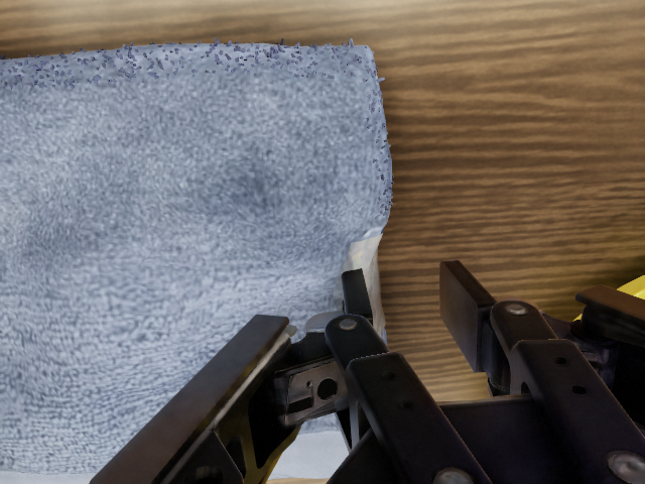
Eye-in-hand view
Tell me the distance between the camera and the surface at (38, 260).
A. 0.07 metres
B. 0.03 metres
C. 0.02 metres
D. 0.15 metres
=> D.
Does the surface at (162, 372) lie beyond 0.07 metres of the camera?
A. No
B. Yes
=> B.
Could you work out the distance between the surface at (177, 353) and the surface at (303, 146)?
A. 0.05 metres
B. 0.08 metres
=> B.
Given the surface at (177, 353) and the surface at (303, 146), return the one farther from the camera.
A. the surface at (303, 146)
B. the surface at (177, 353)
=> B.
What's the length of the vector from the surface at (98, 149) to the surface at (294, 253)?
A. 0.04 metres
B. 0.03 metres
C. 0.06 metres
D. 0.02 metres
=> C.
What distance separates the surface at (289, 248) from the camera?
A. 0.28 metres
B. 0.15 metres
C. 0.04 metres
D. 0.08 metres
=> B.
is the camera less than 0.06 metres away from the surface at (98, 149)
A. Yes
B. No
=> B.
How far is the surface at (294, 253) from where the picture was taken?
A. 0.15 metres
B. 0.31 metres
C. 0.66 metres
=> A.
